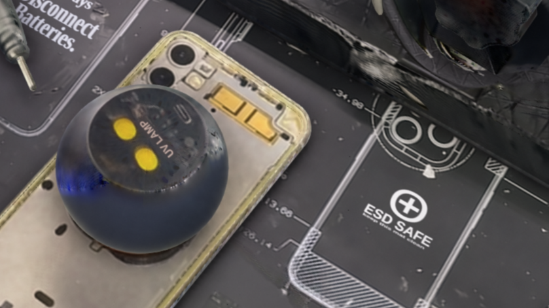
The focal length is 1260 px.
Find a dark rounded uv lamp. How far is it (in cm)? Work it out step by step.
Pixel: (146, 167)
Opposite edges: (55, 168), (229, 168)
Apparent size = 229 - 55 = 174 px
Actual size: about 6.3 cm
Depth = focal length * actual size / apparent size = 1260 * 6.3 / 174 = 45.6 cm
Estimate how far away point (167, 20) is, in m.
0.543
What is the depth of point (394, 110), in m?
0.540
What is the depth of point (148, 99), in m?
0.456
